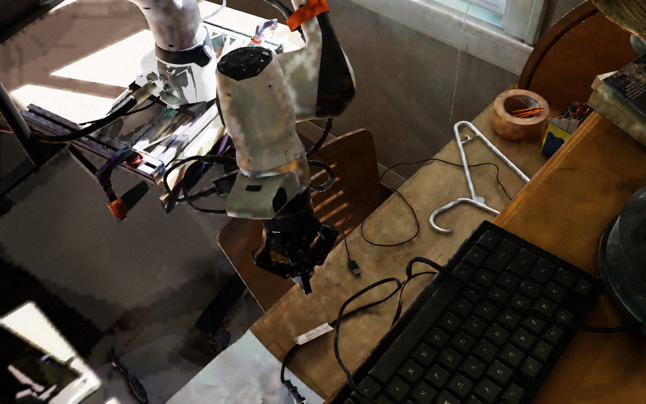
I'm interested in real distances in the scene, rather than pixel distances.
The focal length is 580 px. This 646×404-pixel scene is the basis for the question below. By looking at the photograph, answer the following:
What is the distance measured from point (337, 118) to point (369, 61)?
35.7 centimetres

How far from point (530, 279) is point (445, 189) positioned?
2.193 feet

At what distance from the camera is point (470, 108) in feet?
5.325

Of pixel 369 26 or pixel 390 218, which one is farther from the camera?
pixel 369 26

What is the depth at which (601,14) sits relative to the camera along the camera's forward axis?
1.128 metres

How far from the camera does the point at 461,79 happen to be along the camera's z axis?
158.1cm

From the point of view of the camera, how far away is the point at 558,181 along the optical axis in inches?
24.79

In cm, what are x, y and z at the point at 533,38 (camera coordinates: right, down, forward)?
(48.5, -37.6, 132.4)

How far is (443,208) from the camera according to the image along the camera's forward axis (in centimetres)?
114.3

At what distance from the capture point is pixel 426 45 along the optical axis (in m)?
1.595

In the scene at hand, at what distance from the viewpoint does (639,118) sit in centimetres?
62.2

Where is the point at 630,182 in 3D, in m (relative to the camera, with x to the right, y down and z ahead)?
(0.333, -0.022, 0.623)

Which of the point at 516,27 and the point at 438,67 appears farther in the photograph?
the point at 438,67

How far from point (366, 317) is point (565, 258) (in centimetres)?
49.3

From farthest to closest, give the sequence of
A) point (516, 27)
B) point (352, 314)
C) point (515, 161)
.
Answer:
point (516, 27), point (515, 161), point (352, 314)

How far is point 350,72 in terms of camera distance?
2.490ft

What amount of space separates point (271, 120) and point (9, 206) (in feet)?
6.174
